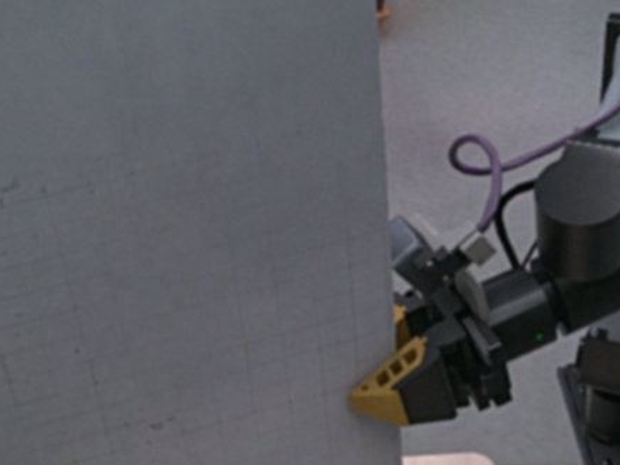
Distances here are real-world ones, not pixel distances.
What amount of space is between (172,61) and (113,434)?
253mm

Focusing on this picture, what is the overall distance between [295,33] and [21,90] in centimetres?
14.5

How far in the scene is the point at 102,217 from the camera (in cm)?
61.3

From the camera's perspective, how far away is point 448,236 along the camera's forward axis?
2.283 feet

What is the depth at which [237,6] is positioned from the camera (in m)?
0.57

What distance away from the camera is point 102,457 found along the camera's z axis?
2.318ft

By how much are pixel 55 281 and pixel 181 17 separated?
0.17 meters

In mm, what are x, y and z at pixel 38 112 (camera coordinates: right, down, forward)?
(-139, -62, 569)

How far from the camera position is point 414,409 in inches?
28.81

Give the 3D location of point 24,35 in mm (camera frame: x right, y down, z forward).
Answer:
(-140, -97, 546)

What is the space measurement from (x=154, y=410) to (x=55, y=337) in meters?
0.09

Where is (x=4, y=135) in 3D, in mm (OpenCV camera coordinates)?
(-157, -50, 570)

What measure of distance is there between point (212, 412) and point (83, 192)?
0.19m

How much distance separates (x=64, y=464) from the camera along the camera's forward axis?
2.295 ft

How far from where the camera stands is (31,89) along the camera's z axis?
56.1 centimetres

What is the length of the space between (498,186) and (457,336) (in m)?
0.10

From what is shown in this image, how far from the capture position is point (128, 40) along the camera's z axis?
564mm

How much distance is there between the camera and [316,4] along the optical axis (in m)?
0.59
